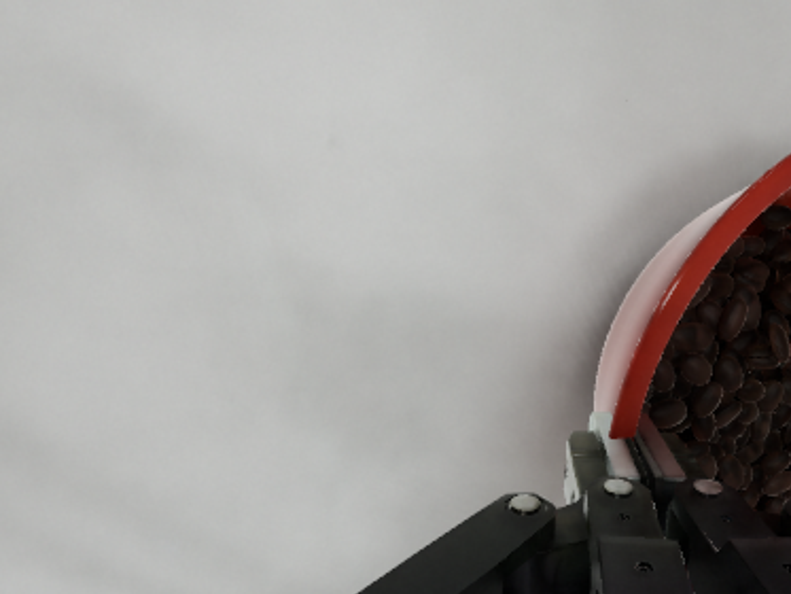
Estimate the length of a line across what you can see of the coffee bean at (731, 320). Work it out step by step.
Physical size ≈ 1.2 cm
Opposite edges: (722, 339), (742, 299)
Size in the image = √((742 − 722)² + (339 − 299)²) = 45 px
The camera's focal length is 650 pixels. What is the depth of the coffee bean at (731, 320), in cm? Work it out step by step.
Depth = focal length × physical size / size in the image = 650 × 1.2 / 45 = 17.3 cm
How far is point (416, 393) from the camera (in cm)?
18.8
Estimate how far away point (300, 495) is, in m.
0.186
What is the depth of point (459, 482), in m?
0.204
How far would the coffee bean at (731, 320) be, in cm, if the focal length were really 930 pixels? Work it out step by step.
Depth = focal length × physical size / size in the image = 930 × 1.2 / 45 = 24.8 cm
